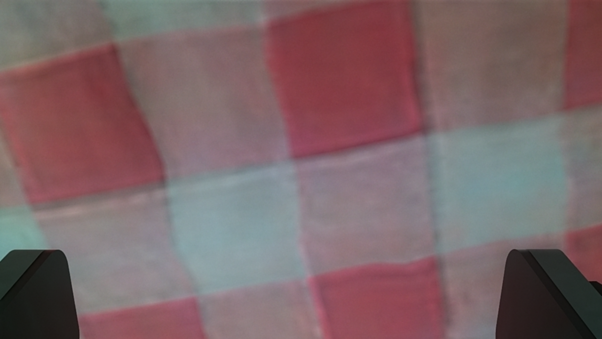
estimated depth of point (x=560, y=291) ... 7.7 cm
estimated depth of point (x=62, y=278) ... 9.0 cm
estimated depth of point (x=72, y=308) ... 9.4 cm
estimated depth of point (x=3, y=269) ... 8.2 cm
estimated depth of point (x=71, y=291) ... 9.4 cm
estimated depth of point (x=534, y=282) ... 8.1 cm
